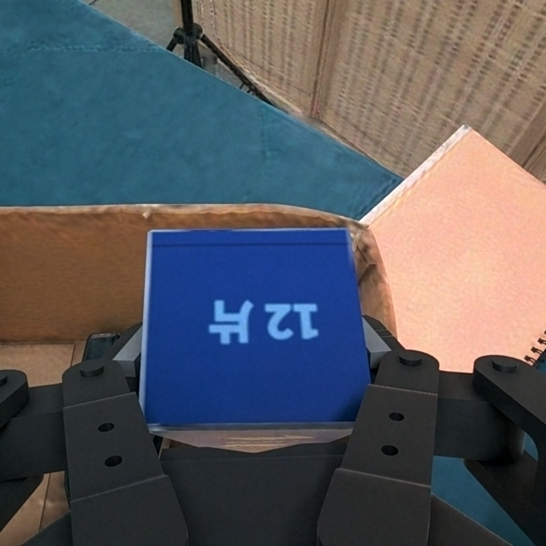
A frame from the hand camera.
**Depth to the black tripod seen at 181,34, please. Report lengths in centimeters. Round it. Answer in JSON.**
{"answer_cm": 109}

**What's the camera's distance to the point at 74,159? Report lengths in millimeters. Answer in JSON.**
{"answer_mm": 404}

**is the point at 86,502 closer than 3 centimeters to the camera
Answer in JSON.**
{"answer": false}

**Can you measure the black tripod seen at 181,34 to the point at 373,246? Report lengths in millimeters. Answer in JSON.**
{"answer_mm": 1031}

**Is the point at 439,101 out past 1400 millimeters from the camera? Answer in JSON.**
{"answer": false}

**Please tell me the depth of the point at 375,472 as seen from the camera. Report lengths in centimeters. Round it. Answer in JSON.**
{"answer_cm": 7}

